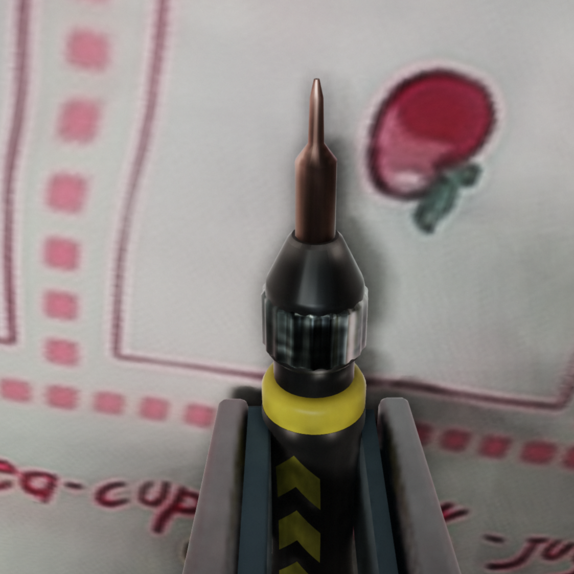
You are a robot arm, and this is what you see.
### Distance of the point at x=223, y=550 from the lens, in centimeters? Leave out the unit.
8.2

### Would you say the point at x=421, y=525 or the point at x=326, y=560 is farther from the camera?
point at x=326, y=560

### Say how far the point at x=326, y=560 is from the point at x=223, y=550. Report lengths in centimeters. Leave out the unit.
3.1

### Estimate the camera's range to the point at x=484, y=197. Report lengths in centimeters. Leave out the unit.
9.6

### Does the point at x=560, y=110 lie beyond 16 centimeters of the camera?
no

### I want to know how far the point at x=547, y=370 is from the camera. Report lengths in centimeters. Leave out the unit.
11.0

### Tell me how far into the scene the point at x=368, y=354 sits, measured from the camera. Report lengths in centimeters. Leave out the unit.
10.7

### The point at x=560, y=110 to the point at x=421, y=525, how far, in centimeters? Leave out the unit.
5.0

